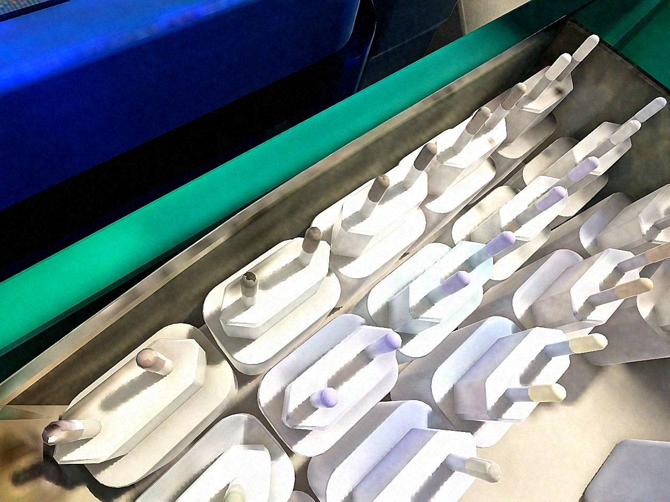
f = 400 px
Input: From the camera's point of view, is the packed charger located at (x=138, y=432) more than 4.4 cm away?
Output: yes
Input: Please estimate how far the packed charger located at (x=138, y=432) lies from the point at (x=338, y=344). Measure in centimeters.
Output: 4.9 cm
Input: What distance is there between the point at (x=320, y=318) and the point at (x=185, y=401)? Measure in centimeters.
Output: 4.4 cm
Input: From this vantage point, how far off is the point at (x=576, y=366)? Measure in centimeters.
Output: 17.7 cm
Input: Camera-to-point at (x=338, y=344) range? Measure in centimeters.
Output: 10.1 cm
Input: How far into the scene is the point at (x=320, y=318), counting from the camera? Measure in centimeters.
Output: 12.3 cm
Input: Quick one: the point at (x=454, y=359) or the point at (x=183, y=264), which is farther out from the camera?
Output: the point at (x=454, y=359)
